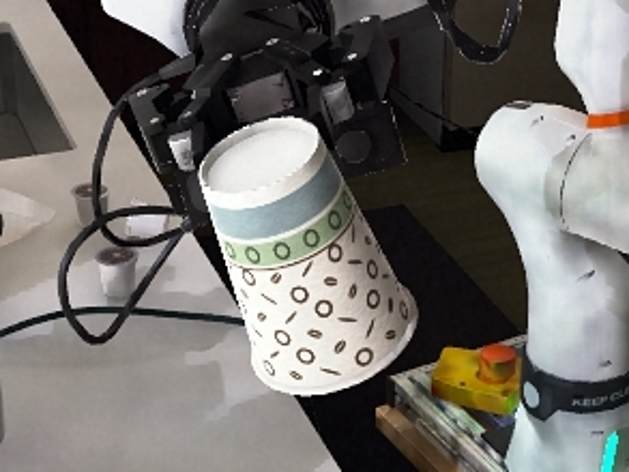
**Question:** Please report the distance between the lens and pixel (520, 342). (Unit: centimetres) Roughly is fine. Answer in JSON.
**Answer:** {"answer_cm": 185}

**Question:** Which of these two is further from the camera: pixel (604, 86), pixel (284, 273)? Answer in JSON.
**Answer:** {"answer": "pixel (604, 86)"}

**Question:** Distance, pixel (537, 275) to pixel (192, 181) in centimetres? Roughly is fine. Answer in JSON.
**Answer:** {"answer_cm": 66}

**Question:** How much further from the lens than pixel (192, 181) is pixel (537, 275) in centimetres? Roughly is fine. Answer in JSON.
**Answer:** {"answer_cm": 59}

**Question:** please estimate depth for pixel (604, 397)
(Unit: centimetres) Roughly is fine. Answer in JSON.
**Answer:** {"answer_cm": 153}

